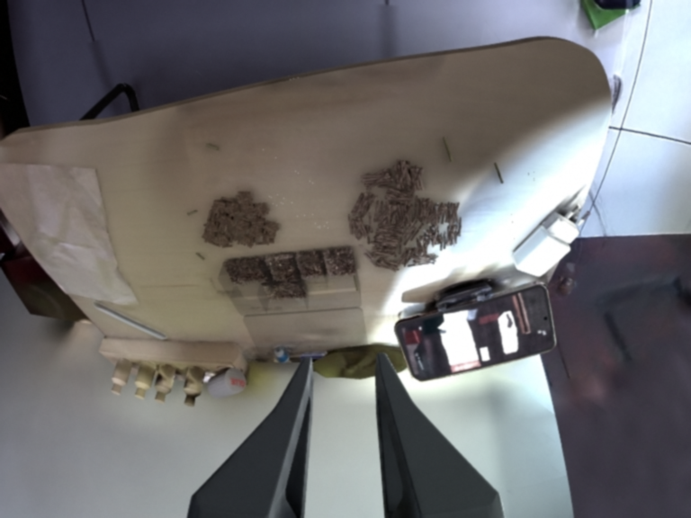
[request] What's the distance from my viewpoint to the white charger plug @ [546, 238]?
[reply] 254 mm
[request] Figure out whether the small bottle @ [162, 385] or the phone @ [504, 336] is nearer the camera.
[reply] the phone
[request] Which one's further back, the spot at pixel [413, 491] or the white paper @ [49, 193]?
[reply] the white paper @ [49, 193]
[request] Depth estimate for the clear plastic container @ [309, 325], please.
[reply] 333 mm
